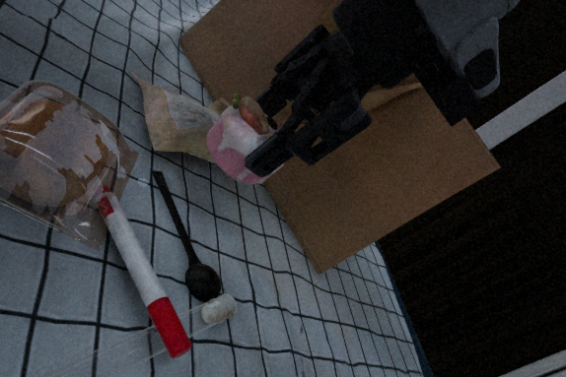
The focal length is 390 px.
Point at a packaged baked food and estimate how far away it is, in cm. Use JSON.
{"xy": [51, 132], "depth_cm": 25.1}
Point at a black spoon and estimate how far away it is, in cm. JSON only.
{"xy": [202, 282], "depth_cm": 33.5}
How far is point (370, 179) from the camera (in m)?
0.50
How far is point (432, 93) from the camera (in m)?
0.31
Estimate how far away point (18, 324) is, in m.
0.22
